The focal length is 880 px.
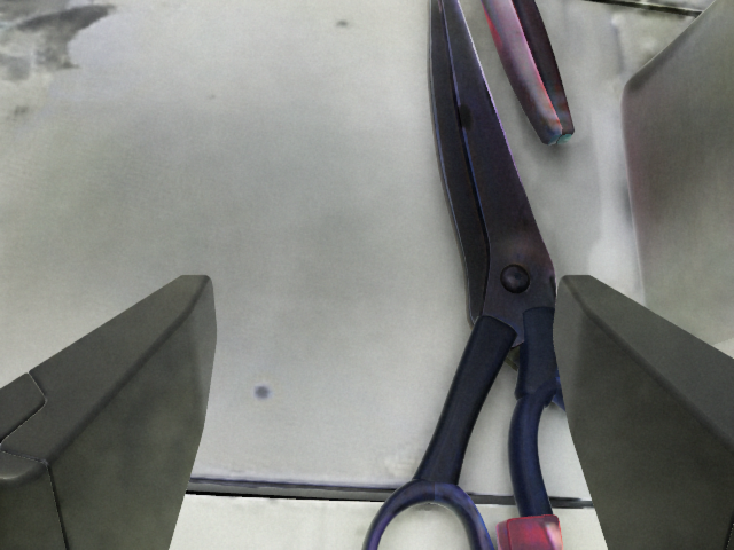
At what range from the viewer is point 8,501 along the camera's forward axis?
0.216 ft

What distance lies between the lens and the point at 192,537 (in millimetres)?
229

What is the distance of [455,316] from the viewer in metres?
0.267

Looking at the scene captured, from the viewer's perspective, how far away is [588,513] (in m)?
0.252

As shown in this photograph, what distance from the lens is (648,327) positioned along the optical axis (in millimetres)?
100

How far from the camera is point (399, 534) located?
0.786ft

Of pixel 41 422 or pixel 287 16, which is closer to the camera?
pixel 41 422

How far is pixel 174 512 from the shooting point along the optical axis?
0.344 ft

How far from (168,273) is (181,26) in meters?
0.087

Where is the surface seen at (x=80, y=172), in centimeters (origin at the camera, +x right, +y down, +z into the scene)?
(-8.5, -3.0, 26.2)

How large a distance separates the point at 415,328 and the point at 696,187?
91mm

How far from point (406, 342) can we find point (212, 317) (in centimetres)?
14.5

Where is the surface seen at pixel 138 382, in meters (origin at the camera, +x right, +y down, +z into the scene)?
(-0.023, 0.011, 0.090)

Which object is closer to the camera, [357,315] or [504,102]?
[357,315]

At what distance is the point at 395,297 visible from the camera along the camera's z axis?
26.6 cm

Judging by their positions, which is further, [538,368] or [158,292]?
[538,368]

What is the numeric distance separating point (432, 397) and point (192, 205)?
0.091 m

